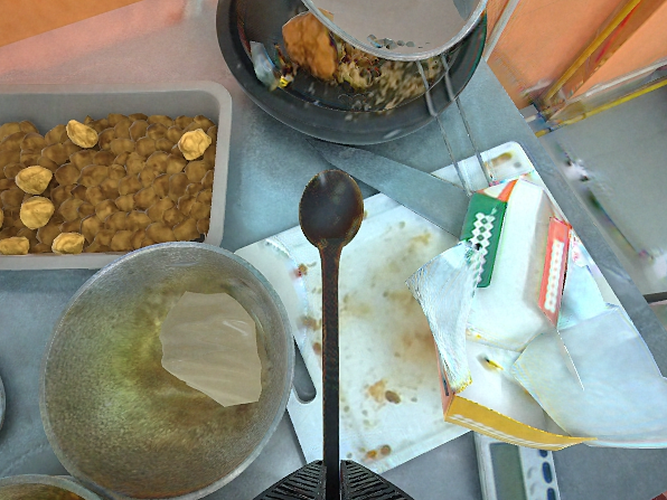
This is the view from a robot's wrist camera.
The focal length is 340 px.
Which sits further from the lens, the strainer located at (428, 19) or the black long handled spoon located at (343, 211)?
A) the strainer
B) the black long handled spoon
A) the strainer
How far back from the lens is the white paper packaging located at (620, 398)?
A) 73.8 centimeters
B) 23.9 centimeters
C) 42.0 centimeters
B) 23.9 centimeters
Estimate the real-world distance between the white paper packaging located at (620, 398) and pixel (268, 131).
A) 40.8 centimeters
B) 23.9 centimeters
A) 40.8 centimeters
quick check: pixel (420, 236) or the beige wavy sheet located at (232, 373) closer to cam?
A) pixel (420, 236)
B) the beige wavy sheet located at (232, 373)
B) the beige wavy sheet located at (232, 373)
Tell me how far it is between the black long handled spoon located at (343, 211) and the beige wavy sheet located at (232, 373).
A) 16.9 centimeters
B) 74.6 centimeters
C) 27.8 centimeters
D) 45.5 centimeters
A) 16.9 centimeters
camera to pixel (57, 298) distance pls
A) 22.2 centimeters
B) 58.0 centimeters
C) 35.8 centimeters
C) 35.8 centimeters
Does pixel (644, 233) appear closer to the camera than pixel (364, 412) in this picture?
A) Yes
B) No
B) No
How far into the scene is pixel (393, 395), counting from the camera?
A) 32.0 centimeters
B) 5.4 centimeters
C) 9.8 centimeters
D) 17.7 centimeters
A) 32.0 centimeters
